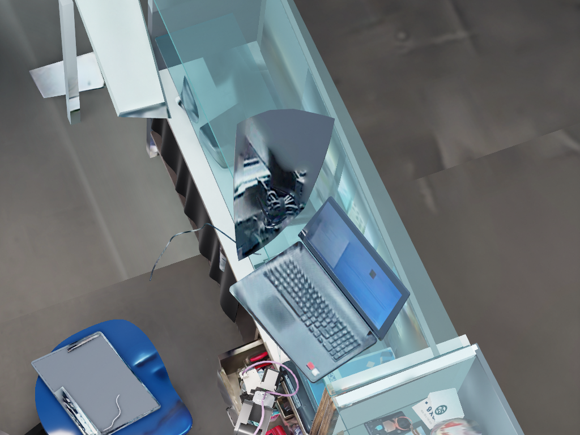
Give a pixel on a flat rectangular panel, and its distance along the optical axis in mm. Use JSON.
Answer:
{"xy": [90, 391], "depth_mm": 4898}

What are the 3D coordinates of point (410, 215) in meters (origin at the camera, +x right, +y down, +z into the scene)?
(0.468, -0.008, 5.881)

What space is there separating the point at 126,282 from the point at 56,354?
736mm

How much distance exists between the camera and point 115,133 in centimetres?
593.3

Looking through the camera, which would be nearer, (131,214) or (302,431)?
(302,431)

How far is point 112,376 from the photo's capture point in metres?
4.930

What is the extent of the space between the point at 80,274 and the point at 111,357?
0.745m

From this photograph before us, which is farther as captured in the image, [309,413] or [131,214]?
[131,214]

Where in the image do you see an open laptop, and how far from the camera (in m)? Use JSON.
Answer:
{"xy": [308, 306], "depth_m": 4.475}

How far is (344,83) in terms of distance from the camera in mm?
6136

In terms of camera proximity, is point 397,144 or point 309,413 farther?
point 397,144

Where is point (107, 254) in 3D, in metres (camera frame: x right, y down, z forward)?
(-0.682, 0.139, 5.688)

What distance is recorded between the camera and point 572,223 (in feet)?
19.454

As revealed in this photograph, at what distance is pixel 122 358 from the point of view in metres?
4.964

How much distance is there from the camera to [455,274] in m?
5.779

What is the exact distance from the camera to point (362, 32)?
6260 millimetres

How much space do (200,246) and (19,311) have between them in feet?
2.442

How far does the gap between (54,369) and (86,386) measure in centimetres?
11.9

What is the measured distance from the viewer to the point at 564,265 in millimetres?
5840
